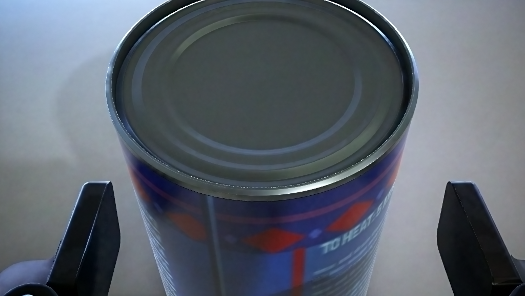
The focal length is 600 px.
The side offset from the fingertips to pixel <398, 22> works out to 2.8 inches to the right.
Seen from the wrist camera, pixel <260, 14> is offset from the fingertips by 0.2 inches to the left.
Measured from the fingertips, pixel <295, 25> is 1.7 inches away.
